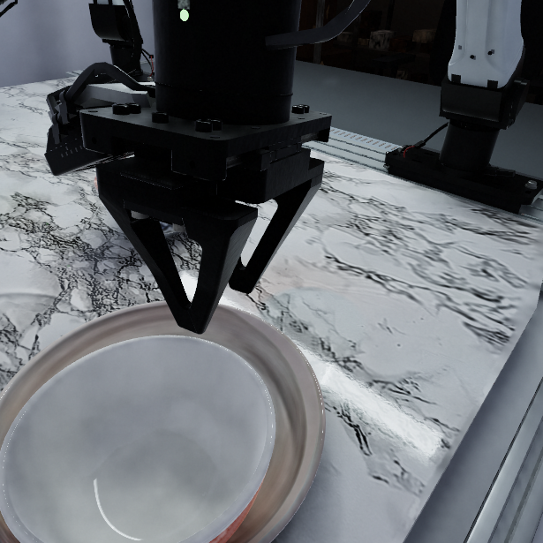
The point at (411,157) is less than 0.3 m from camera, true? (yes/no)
no
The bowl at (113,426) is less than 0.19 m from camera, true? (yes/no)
no
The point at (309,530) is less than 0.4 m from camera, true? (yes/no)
yes
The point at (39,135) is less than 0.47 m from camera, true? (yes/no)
no
